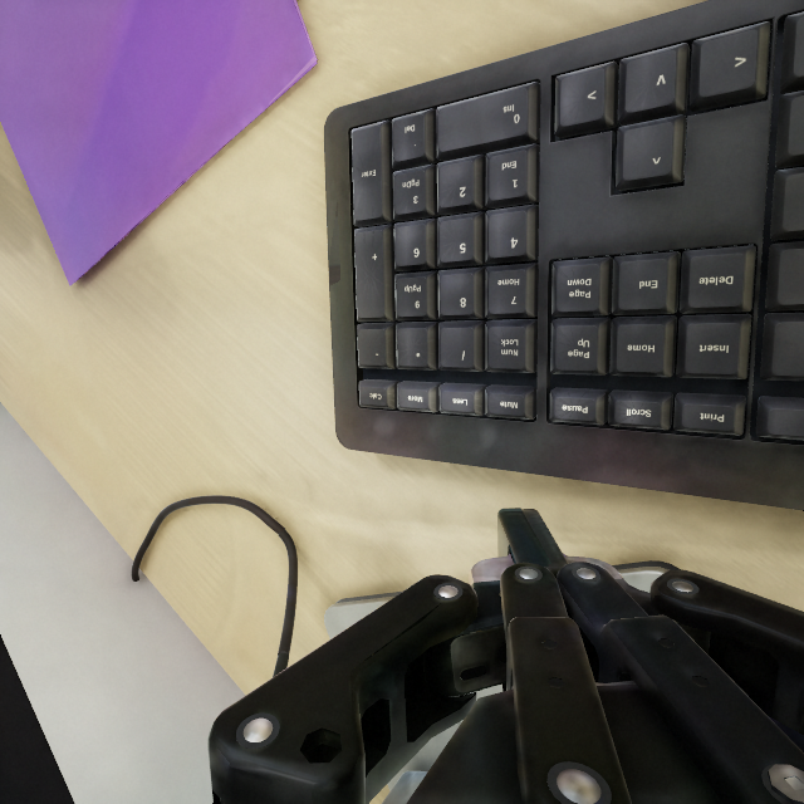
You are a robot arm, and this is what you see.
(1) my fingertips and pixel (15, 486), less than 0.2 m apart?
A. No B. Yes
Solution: A
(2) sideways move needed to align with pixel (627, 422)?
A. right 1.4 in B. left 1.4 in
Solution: A
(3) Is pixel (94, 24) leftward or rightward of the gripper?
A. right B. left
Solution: B
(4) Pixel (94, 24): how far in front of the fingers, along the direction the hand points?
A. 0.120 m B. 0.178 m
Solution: B
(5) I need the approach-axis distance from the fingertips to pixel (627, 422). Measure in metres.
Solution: 0.012 m
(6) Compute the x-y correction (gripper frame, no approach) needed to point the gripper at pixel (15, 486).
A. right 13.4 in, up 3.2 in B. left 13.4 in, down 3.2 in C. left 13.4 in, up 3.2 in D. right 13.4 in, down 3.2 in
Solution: B
